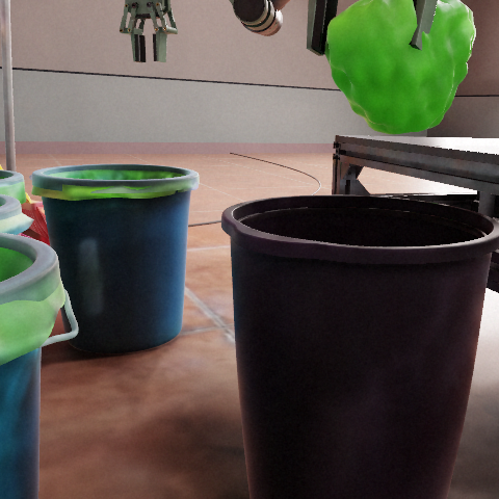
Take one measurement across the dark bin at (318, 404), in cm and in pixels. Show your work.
Real size: about 21.0 cm
Edge pixels: (235, 347), (477, 347)
Apparent size = 477 - 235 = 242 px
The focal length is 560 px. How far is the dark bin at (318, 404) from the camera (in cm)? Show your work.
Distance from the camera = focal length * real size / apparent size = 560 * 21.0 / 242 = 48.6 cm
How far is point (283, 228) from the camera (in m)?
0.612
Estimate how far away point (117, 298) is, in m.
0.891
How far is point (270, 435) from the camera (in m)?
0.479
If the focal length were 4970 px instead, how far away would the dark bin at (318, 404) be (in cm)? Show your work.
Distance from the camera = focal length * real size / apparent size = 4970 * 21.0 / 242 = 431.3 cm
